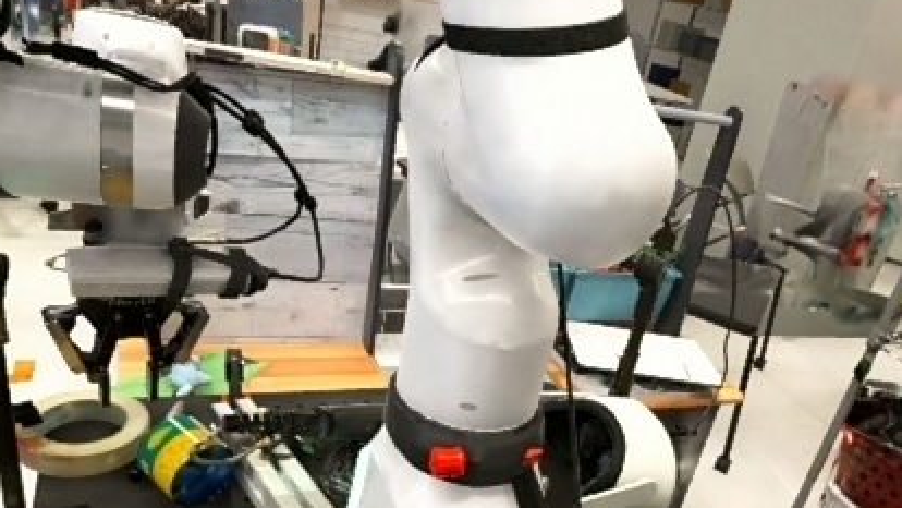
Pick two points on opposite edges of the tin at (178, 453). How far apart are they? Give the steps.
True size ≈ 8.6 cm
Opposite edges: (152, 427), (219, 494)
Size in the image = √((219 − 152)² + (494 − 427)²) = 95 px
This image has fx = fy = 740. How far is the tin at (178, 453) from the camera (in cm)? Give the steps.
Depth = focal length × true size ÷ size in the image = 740 × 8.6 ÷ 95 = 67.0 cm
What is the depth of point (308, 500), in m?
0.651
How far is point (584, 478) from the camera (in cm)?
84.7
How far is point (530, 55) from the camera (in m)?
0.384
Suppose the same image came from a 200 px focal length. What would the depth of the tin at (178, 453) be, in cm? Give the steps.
Depth = focal length × true size ÷ size in the image = 200 × 8.6 ÷ 95 = 18.1 cm
